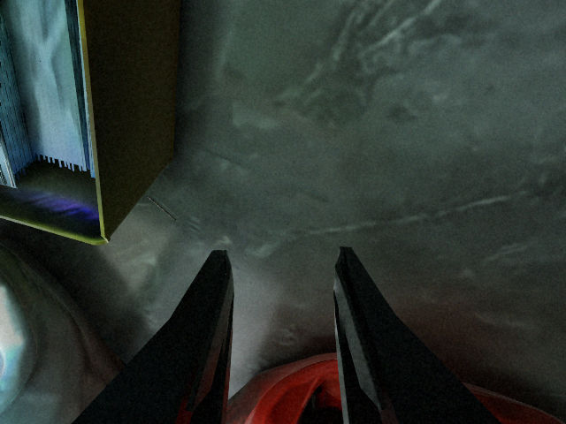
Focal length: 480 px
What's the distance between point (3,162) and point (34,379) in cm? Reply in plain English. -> Estimated: 13.0 centimetres.
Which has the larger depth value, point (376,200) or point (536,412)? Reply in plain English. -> I think point (536,412).
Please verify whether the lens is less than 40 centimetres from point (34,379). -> Yes
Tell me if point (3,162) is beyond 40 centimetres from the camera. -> No
